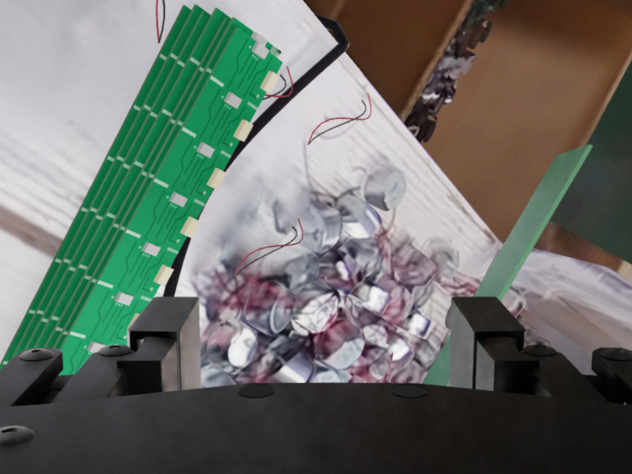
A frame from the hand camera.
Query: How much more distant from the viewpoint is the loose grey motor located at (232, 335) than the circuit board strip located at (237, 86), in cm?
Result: 8.3
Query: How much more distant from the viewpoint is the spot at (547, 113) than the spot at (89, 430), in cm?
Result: 90.1
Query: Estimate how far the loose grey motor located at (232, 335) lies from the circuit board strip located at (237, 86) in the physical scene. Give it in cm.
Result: 13.3
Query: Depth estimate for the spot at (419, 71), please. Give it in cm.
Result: 70.9
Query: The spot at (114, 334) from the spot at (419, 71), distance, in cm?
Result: 40.0
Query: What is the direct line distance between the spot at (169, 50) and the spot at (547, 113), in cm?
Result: 68.4
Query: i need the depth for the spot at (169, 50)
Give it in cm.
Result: 37.7
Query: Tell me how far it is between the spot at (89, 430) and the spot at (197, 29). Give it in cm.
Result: 29.6
